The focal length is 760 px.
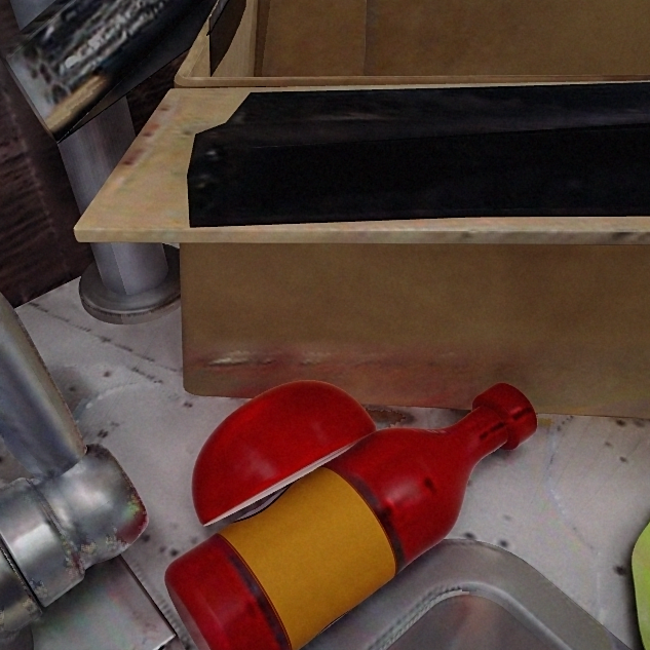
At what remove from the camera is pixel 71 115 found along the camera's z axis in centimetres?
22.4

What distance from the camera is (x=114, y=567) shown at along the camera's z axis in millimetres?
192

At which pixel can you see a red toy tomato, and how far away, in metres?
(305, 425), 0.191 metres

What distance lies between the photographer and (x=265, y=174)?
13.9cm

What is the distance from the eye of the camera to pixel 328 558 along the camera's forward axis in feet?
0.580

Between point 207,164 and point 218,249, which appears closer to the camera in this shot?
point 207,164

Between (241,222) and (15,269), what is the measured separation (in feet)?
0.612

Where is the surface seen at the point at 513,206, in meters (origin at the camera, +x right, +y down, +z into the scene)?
(0.032, -0.020, 0.130)

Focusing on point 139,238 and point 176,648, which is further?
point 176,648

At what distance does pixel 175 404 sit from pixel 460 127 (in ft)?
0.488

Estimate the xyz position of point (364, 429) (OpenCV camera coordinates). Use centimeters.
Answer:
(1.0, 2.8, 20.0)

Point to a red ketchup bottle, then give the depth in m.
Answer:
(403, 496), 0.188 m

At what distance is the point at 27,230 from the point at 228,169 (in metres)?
0.169

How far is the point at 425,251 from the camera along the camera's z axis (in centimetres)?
19.9

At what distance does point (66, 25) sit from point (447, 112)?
118 millimetres

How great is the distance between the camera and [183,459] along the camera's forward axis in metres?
0.238

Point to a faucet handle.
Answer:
[56,546]

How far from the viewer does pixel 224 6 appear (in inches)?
7.87

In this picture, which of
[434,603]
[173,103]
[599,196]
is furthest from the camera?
[434,603]

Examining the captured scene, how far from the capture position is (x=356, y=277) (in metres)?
0.208
